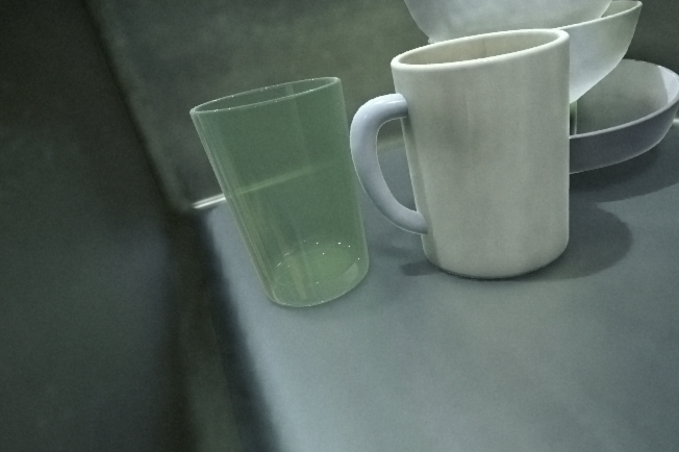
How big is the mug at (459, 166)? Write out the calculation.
True size ≈ 12.8 cm
Endpoints: (459, 38), (459, 275)
Apparent size = 275 − 38 = 237 px
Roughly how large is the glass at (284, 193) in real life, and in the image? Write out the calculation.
True size ≈ 11.4 cm
Endpoints: (263, 87), (307, 305)
Apparent size = √((307 − 263)² + (305 − 87)²) = 222 px
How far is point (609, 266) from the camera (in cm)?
20.1
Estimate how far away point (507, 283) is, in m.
0.202
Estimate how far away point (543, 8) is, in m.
0.275
